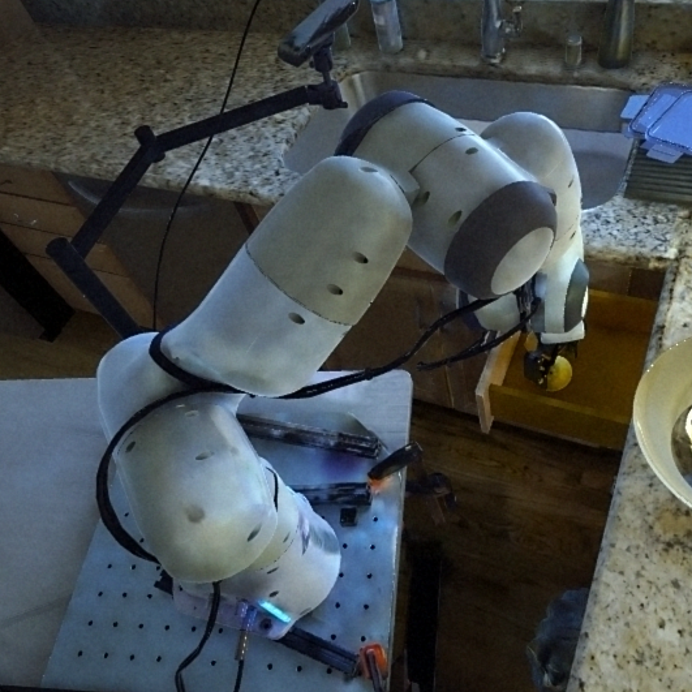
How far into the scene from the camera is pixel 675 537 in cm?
79.5

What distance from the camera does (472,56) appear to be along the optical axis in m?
1.537

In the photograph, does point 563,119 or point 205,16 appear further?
point 205,16

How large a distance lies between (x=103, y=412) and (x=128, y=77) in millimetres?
1568

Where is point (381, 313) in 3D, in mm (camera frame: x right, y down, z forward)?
(93, -84, 1642)

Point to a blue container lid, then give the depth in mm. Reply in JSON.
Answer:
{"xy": [682, 115], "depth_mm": 1198}

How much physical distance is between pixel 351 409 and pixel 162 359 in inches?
20.56

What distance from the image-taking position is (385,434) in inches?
38.75

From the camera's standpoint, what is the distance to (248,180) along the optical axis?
4.758 feet

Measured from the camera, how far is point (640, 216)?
1.119 metres

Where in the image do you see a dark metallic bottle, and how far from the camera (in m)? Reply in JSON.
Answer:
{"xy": [614, 54], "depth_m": 1.356}

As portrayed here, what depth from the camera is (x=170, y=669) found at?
84.7cm

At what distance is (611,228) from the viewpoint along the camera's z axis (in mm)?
1120

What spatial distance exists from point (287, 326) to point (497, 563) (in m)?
1.446

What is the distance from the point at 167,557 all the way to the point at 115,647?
49.1 centimetres

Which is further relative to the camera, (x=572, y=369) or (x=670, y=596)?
(x=572, y=369)

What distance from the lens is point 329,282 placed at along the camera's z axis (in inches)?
18.53

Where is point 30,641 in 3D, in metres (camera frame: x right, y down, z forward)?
(-0.441, 0.416, 0.932)
